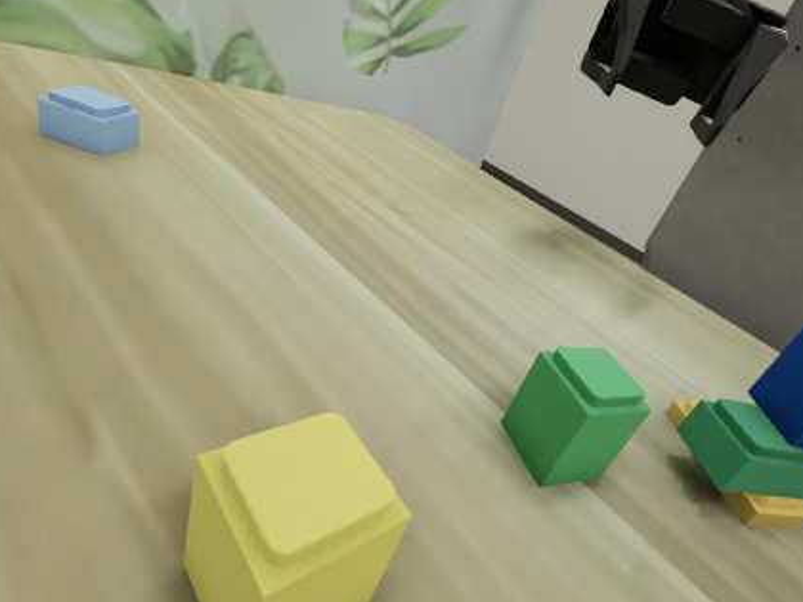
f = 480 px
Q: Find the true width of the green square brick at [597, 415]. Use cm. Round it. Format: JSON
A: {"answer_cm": 4}
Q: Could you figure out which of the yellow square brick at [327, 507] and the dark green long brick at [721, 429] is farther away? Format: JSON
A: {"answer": "dark green long brick"}
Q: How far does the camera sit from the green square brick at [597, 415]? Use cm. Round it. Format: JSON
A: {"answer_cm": 16}
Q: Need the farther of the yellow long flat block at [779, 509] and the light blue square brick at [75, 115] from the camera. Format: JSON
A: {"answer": "light blue square brick"}
